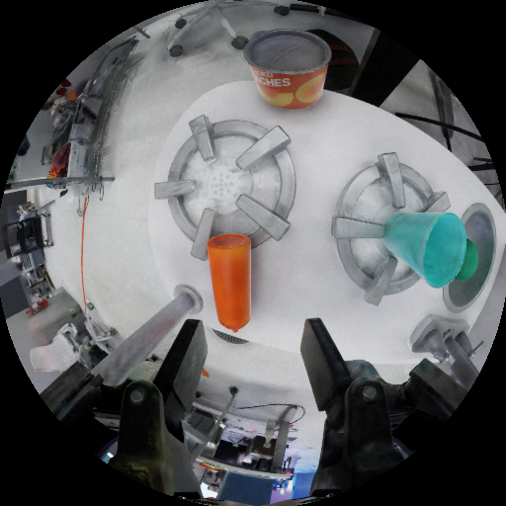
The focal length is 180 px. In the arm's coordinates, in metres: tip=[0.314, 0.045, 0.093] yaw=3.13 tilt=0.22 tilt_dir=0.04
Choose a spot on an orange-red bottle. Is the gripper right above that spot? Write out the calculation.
Orange-red bottle: at (225, 287)
Where the gripper would land: (275, 263)
Error right in the image ≈ -0.035 m
Error up in the image ≈ -0.007 m
Image right, in the arm's axes = (cos(yaw), sin(yaw)) = (cos(3.13), sin(3.13)) = (-1.000, 0.012)
Image up, in the arm's axes = (-sin(yaw), cos(yaw)) = (-0.012, -1.000)
Move = error right * image right + error up * image up = -0.035 * (-1.000, 0.012) + (-0.007) * (-0.012, -1.000) = (0.035, 0.007) m
Target = tip + move = (0.314, 0.045) + (0.035, 0.007) = (0.349, 0.052) m
Distance to move = sqrt(0.035^2 + 0.007^2) = 0.036 m
Lined up (within 0.02 m)? 0.036 >= 0.02, so no
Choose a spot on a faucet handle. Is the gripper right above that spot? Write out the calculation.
Faucet handle: at (430, 341)
Where the gripper would land: (275, 263)
Error right in the image ≈ 0.219 m
Error up in the image ≈ -0.085 m
Image right, in the arm's axes = (cos(yaw), sin(yaw)) = (cos(3.13), sin(3.13)) = (-1.000, 0.012)
Image up, in the arm's axes = (-sin(yaw), cos(yaw)) = (-0.012, -1.000)
Move = error right * image right + error up * image up = 0.219 * (-1.000, 0.012) + (-0.085) * (-0.012, -1.000) = (-0.218, 0.088) m
Target = tip + move = (0.314, 0.045) + (-0.218, 0.088) = (0.096, 0.133) m
Distance to move = sqrt((-0.218)^2 + 0.088^2) = 0.235 m
Lined up (within 0.02 m)? 0.235 >= 0.02, so no
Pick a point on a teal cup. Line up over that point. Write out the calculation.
Teal cup: at (418, 232)
Where the gripper would land: (275, 263)
Error right in the image ≈ 0.096 m
Error up in the image ≈ 0.050 m
Image right, in the arm's axes = (cos(yaw), sin(yaw)) = (cos(3.13), sin(3.13)) = (-1.000, 0.012)
Image up, in the arm's axes = (-sin(yaw), cos(yaw)) = (-0.012, -1.000)
Move = error right * image right + error up * image up = 0.096 * (-1.000, 0.012) + 0.050 * (-0.012, -1.000) = (-0.097, -0.049) m
Target = tip + move = (0.314, 0.045) + (-0.097, -0.049) = (0.217, -0.004) m
Distance to move = sqrt((-0.097)^2 + (-0.049)^2) = 0.109 m
Lined up to begin with (within 0.02 m)? 0.109 >= 0.02, so no
